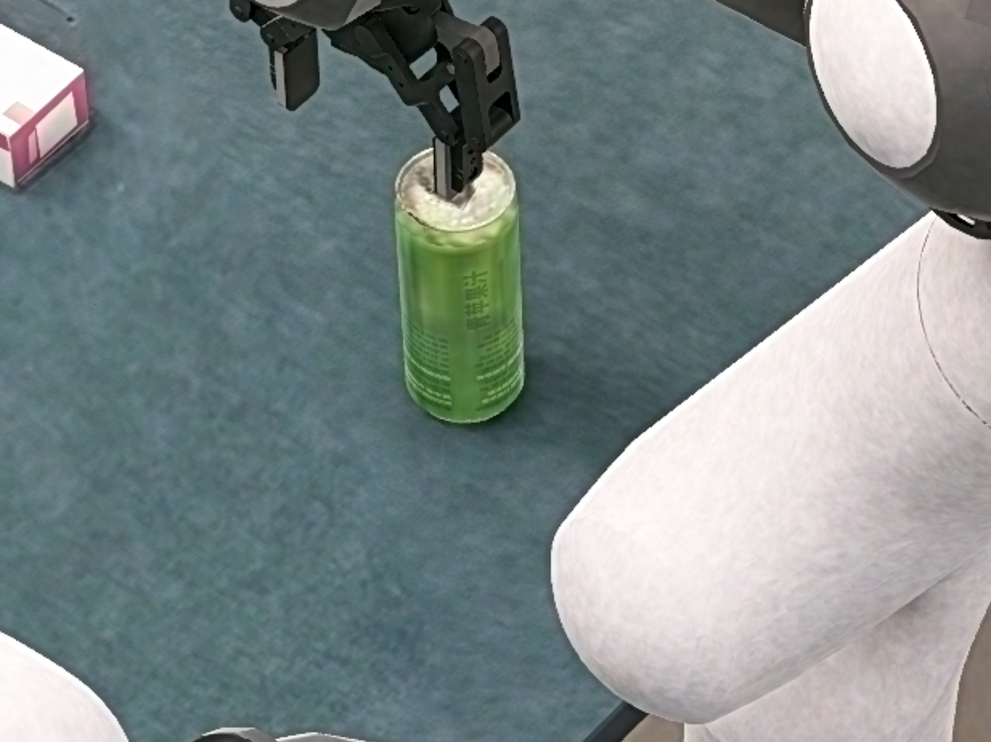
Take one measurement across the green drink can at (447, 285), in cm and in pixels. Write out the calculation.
Physical span ≈ 5.7 cm
Edge pixels: (400, 287), (520, 282)
Span in the image = √((520 - 400)² + (287 - 282)²) = 120 px
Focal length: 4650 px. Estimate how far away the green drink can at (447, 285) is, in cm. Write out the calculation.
Depth = focal length · physical span / span in the image = 4650 · 5.7 / 120 = 220.9 cm
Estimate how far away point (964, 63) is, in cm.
146.8
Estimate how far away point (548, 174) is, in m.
2.389
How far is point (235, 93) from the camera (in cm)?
243.2
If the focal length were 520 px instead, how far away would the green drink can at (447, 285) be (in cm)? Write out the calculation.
Depth = focal length · physical span / span in the image = 520 · 5.7 / 120 = 24.7 cm
